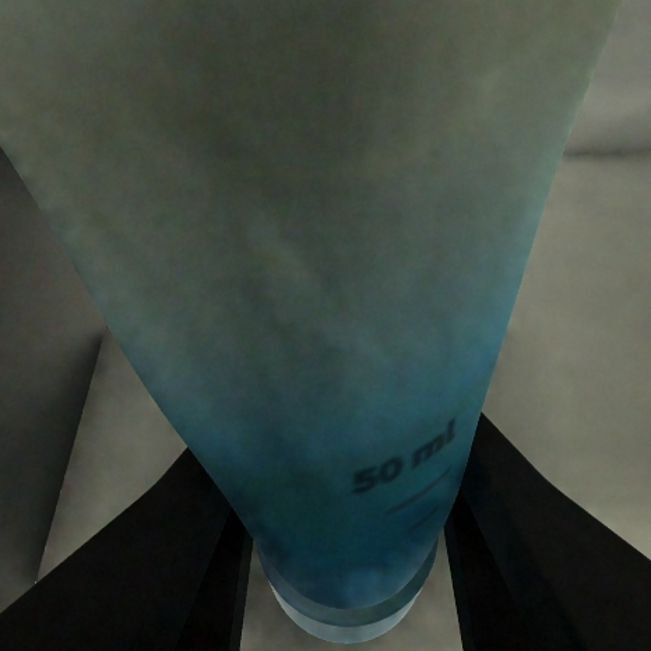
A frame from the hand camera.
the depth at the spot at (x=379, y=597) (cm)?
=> Around 9.8 centimeters.
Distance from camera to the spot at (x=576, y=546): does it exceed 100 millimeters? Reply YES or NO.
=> NO.
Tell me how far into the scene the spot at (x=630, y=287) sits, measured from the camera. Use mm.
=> Around 222 millimeters.
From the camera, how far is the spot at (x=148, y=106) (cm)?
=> Around 3.3 centimeters.
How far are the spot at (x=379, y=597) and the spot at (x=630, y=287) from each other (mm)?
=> Around 174 millimeters.
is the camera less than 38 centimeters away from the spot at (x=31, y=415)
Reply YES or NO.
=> YES.
